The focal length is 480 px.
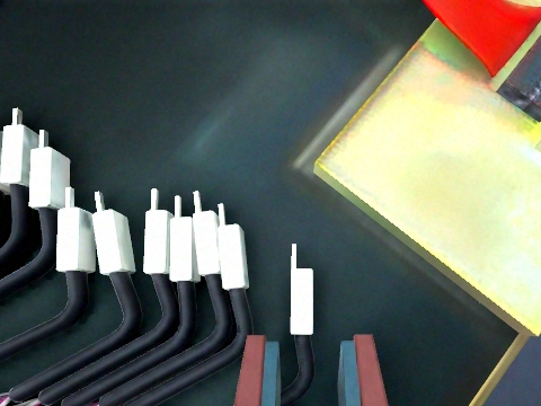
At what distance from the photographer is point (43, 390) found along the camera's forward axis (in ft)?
0.437

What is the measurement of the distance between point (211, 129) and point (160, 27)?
41 millimetres

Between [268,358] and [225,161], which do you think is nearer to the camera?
[268,358]

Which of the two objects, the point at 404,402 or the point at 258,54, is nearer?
the point at 404,402

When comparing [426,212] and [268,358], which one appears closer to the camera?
[268,358]

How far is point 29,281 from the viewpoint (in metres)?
0.142

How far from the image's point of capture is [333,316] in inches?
5.54

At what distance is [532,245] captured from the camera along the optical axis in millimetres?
130

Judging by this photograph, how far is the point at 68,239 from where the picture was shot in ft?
0.454

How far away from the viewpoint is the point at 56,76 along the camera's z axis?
0.536 feet

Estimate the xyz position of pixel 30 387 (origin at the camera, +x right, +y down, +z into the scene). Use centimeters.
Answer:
(-6.4, 4.9, 13.2)

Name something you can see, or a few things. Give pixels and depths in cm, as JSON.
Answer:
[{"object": "yellow board", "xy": [514, 203], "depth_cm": 13.3}]

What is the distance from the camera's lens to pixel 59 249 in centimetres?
13.8

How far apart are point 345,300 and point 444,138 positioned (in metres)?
0.057

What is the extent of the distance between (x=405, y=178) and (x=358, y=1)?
0.068 metres

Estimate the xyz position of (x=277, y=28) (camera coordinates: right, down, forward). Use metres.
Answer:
(0.003, -0.059, 0.162)

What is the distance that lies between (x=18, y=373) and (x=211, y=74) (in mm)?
107

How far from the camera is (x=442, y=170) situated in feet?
0.448
